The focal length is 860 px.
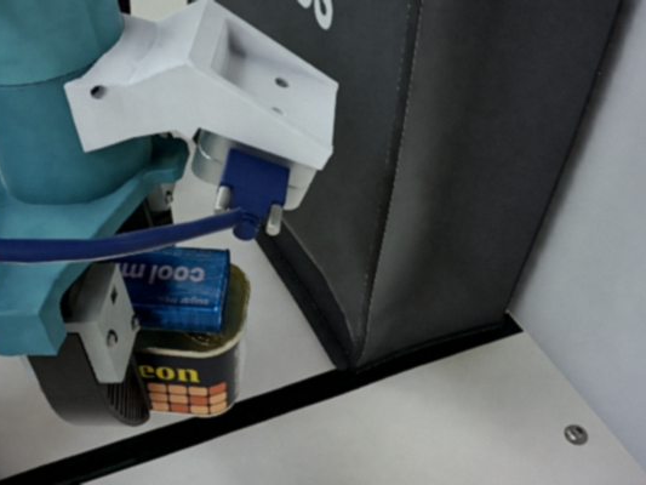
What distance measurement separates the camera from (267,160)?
295 mm

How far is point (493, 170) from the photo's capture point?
46.9 centimetres

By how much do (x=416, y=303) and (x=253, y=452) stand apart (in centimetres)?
13.0

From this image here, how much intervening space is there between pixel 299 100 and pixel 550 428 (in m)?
0.28

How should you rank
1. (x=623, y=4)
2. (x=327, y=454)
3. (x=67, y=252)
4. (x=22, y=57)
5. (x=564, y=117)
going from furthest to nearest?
(x=327, y=454) > (x=564, y=117) > (x=623, y=4) > (x=22, y=57) > (x=67, y=252)

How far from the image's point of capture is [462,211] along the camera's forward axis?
19.27 inches

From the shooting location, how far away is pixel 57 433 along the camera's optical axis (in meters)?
0.46

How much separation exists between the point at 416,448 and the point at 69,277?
260 mm

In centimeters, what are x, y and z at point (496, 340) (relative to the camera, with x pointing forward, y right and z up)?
(54.5, 10.9, -6.1)

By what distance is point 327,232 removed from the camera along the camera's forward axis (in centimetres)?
50.7

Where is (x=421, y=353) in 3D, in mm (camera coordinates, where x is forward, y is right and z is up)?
(530, 60, -68)

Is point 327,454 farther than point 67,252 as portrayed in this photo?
Yes

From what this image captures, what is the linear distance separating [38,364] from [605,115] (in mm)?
303

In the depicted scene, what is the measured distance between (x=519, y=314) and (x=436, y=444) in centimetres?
11.6

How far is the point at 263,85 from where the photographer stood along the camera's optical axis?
1.000 ft

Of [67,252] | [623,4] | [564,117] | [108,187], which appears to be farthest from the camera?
[564,117]

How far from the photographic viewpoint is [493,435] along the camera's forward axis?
0.49 meters

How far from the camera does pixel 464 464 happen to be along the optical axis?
1.560ft

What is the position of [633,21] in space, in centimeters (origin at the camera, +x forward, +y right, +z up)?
(41.2, 14.7, 10.5)

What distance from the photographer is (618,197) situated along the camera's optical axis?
0.45 meters

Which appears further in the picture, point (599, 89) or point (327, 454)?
point (327, 454)

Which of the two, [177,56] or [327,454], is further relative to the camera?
[327,454]

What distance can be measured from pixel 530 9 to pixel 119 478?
1.022ft
